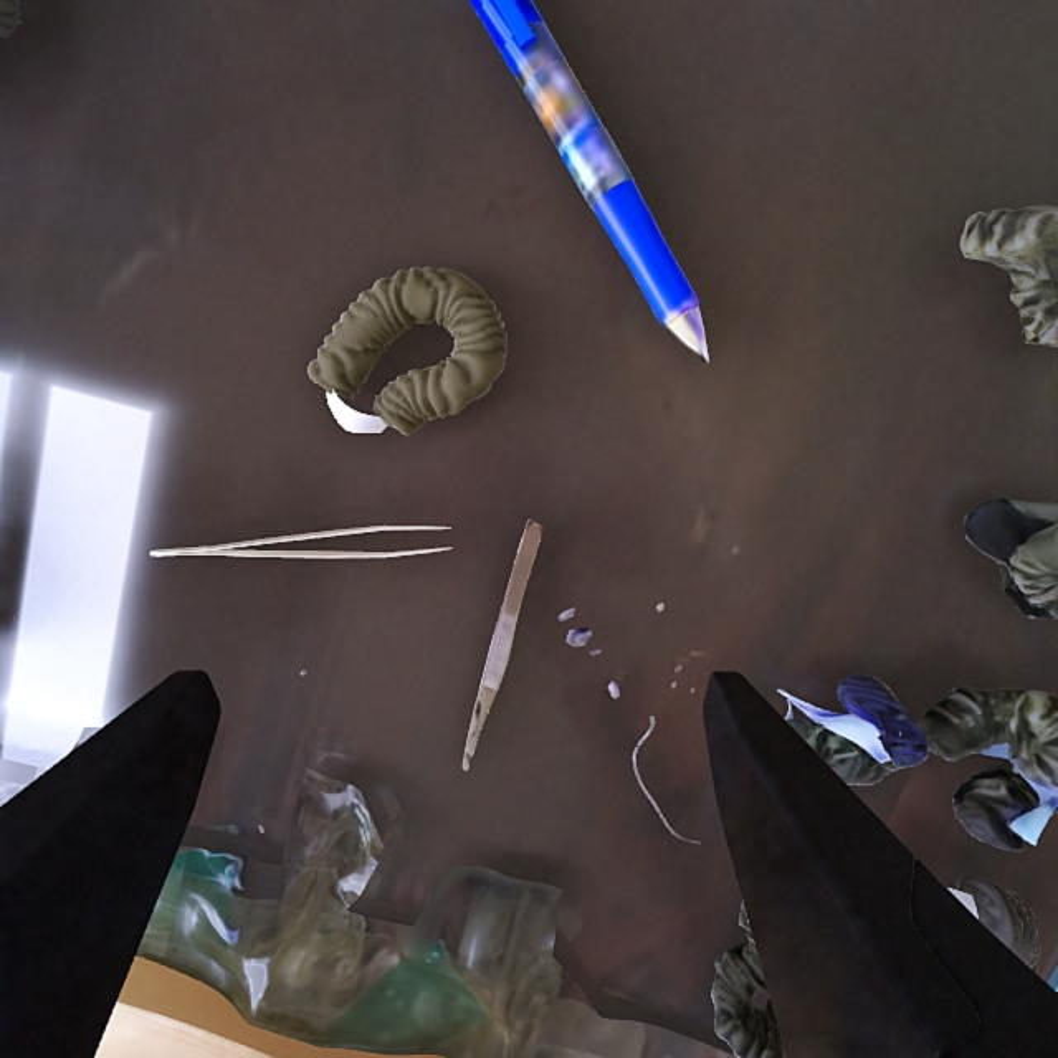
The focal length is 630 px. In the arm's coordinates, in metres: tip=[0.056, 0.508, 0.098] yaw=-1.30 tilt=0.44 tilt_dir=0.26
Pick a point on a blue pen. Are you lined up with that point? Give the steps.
Blue pen: pixel (638, 245)
Going straight down, the gripper lands at: (496, 545)
Error right in the picture ≈ 0.045 m
Error up in the picture ≈ 0.093 m
Picture right, in the arm's axes = (cos(yaw), sin(yaw)) = (cos(-1.30), sin(-1.30)) = (0.267, -0.964)
Picture up, in the arm's axes = (-sin(yaw), cos(yaw)) = (0.964, 0.267)
Move = error right × picture right + error up × picture up = 0.045 × (0.267, -0.964) + 0.093 × (0.964, 0.267) = (0.102, -0.019) m
New position = tip + move = (0.056, 0.508) + (0.102, -0.019) = (0.158, 0.489) m
Length of the move = √(0.102² + (-0.019)²) = 0.104 m
Lined up (within 0.02 m)? 0.104 ≥ 0.02, so no
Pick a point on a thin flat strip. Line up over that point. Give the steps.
Thin flat strip: pixel (495, 667)
Going straight down, the gripper lands at: (496, 545)
Error right in the picture ≈ -0.001 m
Error up in the picture ≈ -0.042 m
Picture right, in the arm's axes = (cos(yaw), sin(yaw)) = (cos(-1.30), sin(-1.30)) = (0.267, -0.964)
Picture up, in the arm's axes = (-sin(yaw), cos(yaw)) = (0.964, 0.267)
Move = error right × picture right + error up × picture up = -0.001 × (0.267, -0.964) + (-0.042) × (0.964, 0.267) = (-0.041, -0.010) m
New position = tip + move = (0.056, 0.508) + (-0.041, -0.010) = (0.015, 0.498) m
Length of the move = √((-0.041)² + (-0.010)²) = 0.042 m
Lined up before the move (within 0.02 m)? 0.042 ≥ 0.02, so no
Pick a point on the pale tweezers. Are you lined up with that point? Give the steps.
Pale tweezers: pixel (334, 556)
Going straight down, the gripper lands at: (496, 545)
Error right in the picture ≈ -0.053 m
Error up in the picture ≈ -0.002 m
Picture right, in the arm's axes = (cos(yaw), sin(yaw)) = (cos(-1.30), sin(-1.30)) = (0.267, -0.964)
Picture up, in the arm's axes = (-sin(yaw), cos(yaw)) = (0.964, 0.267)
Move = error right × picture right + error up × picture up = -0.053 × (0.267, -0.964) + (-0.002) × (0.964, 0.267) = (-0.016, 0.051) m
New position = tip + move = (0.056, 0.508) + (-0.016, 0.051) = (0.040, 0.559) m
Length of the move = √((-0.016)² + 0.051²) = 0.053 m
Lined up (within 0.02 m)? 0.053 ≥ 0.02, so no
